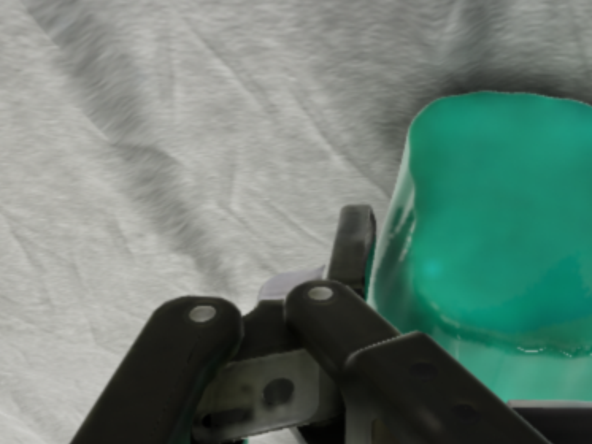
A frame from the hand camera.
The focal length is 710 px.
1. please estimate depth for the spot at x=416, y=145
Give it in millimetres.
approx. 142 mm
2. Depth comparison between the spot at x=411, y=2 and the spot at x=97, y=436: which is farther?
the spot at x=411, y=2
3. is the spot at x=10, y=346 more distant from the lens than the spot at x=75, y=80
yes
4. What depth would a depth sensor at the camera report for the spot at x=273, y=349, in millimetres?
approx. 115 mm
5. Range to the spot at x=540, y=436, in millimetres?
approx. 80 mm
6. I need the actual distance from the spot at x=273, y=349 to the spot at x=75, y=80, not the on-screen one. Give it in millimetres.
approx. 82 mm
7. Judging from the image, how far is the spot at x=411, y=2 from the spot at x=540, y=436, in millimetres?
approx. 85 mm
8. What is the distance between the spot at x=10, y=346 and the spot at x=416, y=145, measured point to point, in millimetres?
approx. 255 mm
